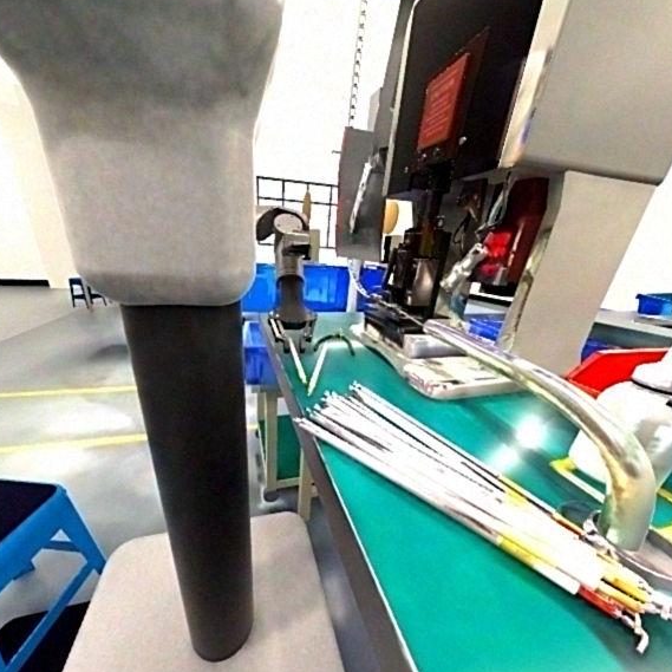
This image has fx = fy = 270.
Operator: Say whether the white plastic squeeze bottle near (652, 399) is located less than 200 millimeters from the camera that shot this.
Robot: No
Operator: Is the white sleeved rod near (537, 503) more distant from the camera than 300 millimeters?
Robot: No
Operator: Q: distance between the white sleeved rod near (537, 503) and the white plastic squeeze bottle near (652, 399)? Report lengths in millimetres.
Robot: 120
Operator: So how far away from us is the crimping press near (572, 178) in this picture? Report lengths in millimetres.
Robot: 354
Operator: What is the distance between the camera and the spot at pixel (663, 147)? Report lengths in millimetres.
Robot: 384
